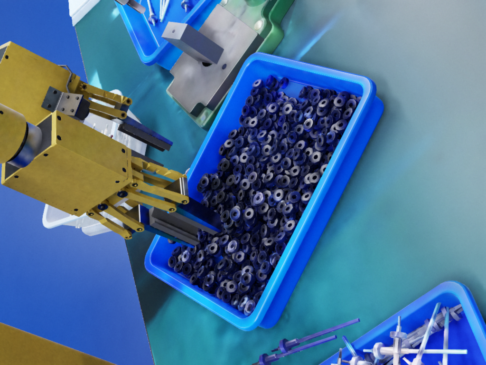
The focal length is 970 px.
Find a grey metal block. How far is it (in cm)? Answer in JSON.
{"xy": [179, 35], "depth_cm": 121.1}
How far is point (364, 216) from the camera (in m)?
1.011
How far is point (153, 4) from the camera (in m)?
1.492
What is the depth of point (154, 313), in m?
1.190
